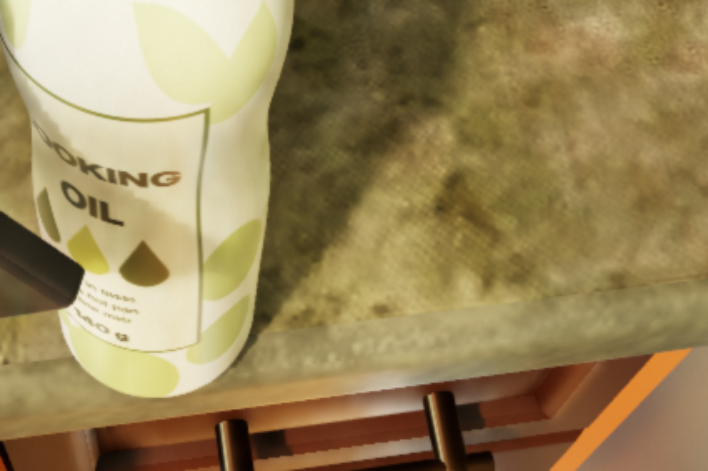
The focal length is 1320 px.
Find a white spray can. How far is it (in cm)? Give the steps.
Position in the image: (114, 40)
Edges: (14, 81), (277, 81)
Size in pixels = 277 − 14 = 263 px
Physical size ≈ 4.6 cm
Depth = focal length × physical size ÷ size in pixels = 1320 × 4.6 ÷ 263 = 23.1 cm
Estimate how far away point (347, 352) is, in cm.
37.3
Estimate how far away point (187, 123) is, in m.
0.227
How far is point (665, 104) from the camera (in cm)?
42.0
